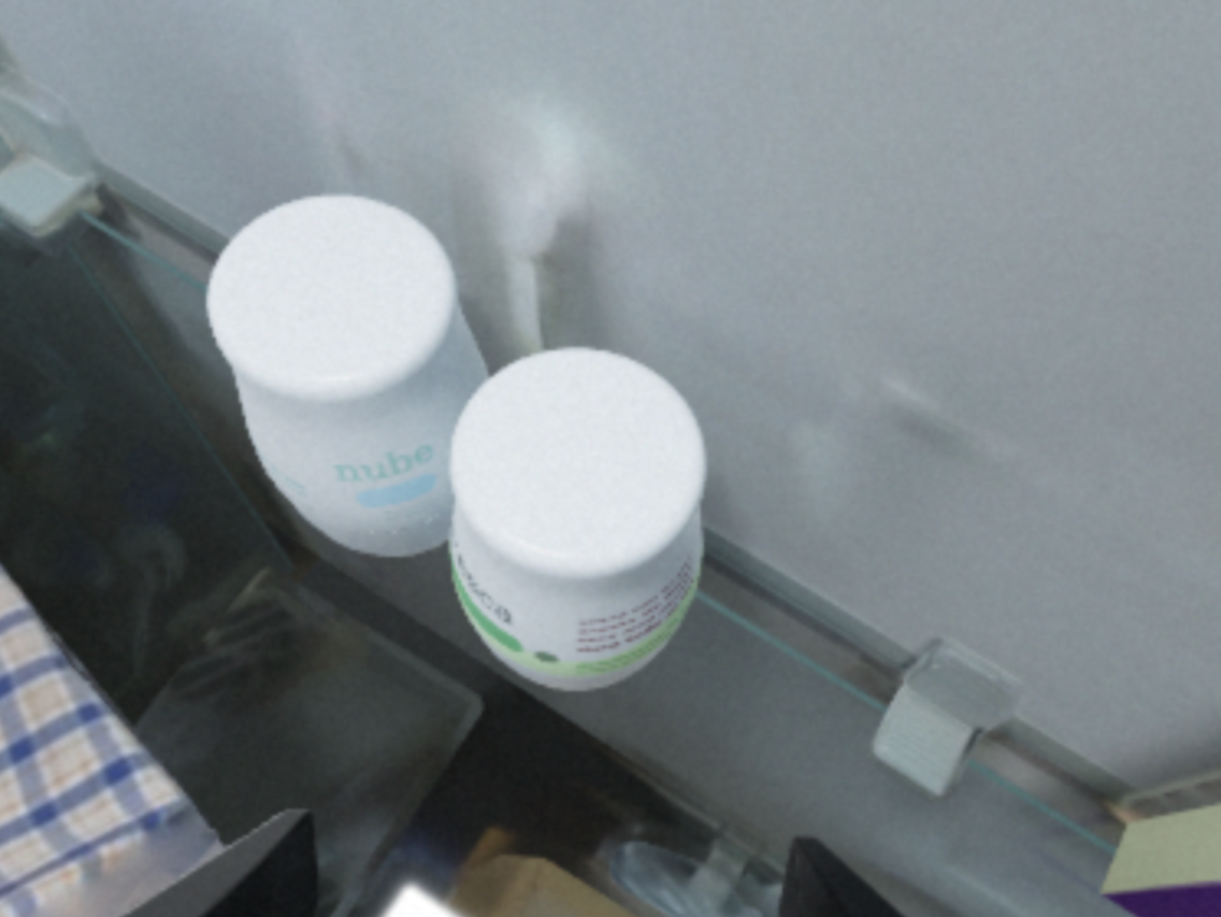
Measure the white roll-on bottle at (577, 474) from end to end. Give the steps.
True size ≈ 6.7 cm
Opposite edges: (577, 347), (577, 677)
Apparent size = 677 - 347 = 330 px
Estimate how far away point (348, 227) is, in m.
0.183
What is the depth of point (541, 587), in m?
0.170
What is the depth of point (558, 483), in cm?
16.6
